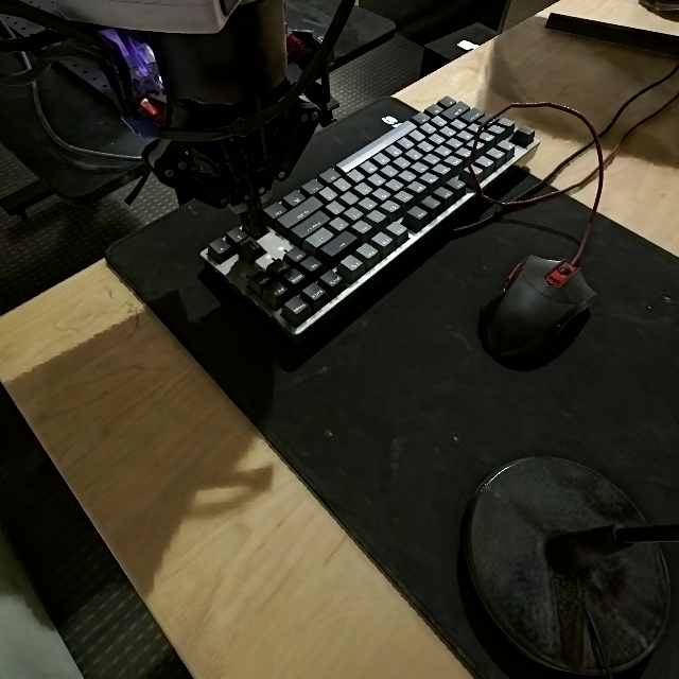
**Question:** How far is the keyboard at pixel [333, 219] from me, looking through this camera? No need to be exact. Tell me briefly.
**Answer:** Depth: 41 centimeters.

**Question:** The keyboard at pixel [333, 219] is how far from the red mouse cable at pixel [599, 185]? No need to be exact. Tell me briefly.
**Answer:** Best guess: 25 centimeters.

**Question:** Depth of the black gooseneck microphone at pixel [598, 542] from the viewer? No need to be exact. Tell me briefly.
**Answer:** Somewhere near 23 centimeters.

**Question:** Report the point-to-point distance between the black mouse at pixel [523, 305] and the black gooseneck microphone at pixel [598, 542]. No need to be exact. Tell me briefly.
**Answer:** Looks like 18 centimeters.

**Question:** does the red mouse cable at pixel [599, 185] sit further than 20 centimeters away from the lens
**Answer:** Yep

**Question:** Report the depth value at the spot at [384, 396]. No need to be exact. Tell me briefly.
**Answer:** Roughly 34 centimeters from the viewpoint.

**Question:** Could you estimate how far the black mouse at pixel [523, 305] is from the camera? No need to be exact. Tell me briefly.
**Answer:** 35 centimeters from the camera.

